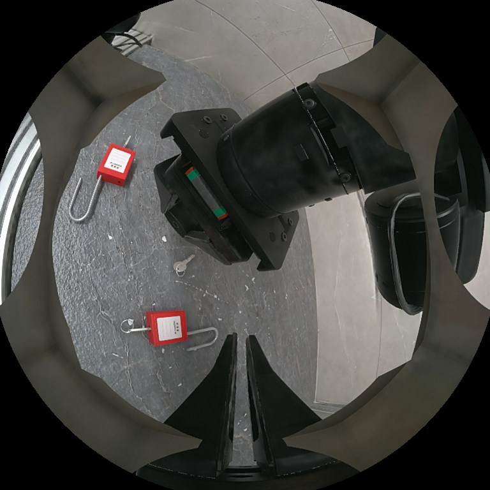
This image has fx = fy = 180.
How big is the sideways gap from the hand to the red padlock at (115, 155), and which way?
Left 15 centimetres
The gripper should point straight at the spot at (112, 198). How far must it move in each in-plane direction?
Left 16 centimetres and up 8 centimetres
To get the tool pointing straight at the spot at (224, 237), which way do I go and by how much?
Left 1 centimetre and up 6 centimetres
Please tell me how far I should go up or down in the gripper frame to center on the red padlock at (115, 155).
Up 13 centimetres
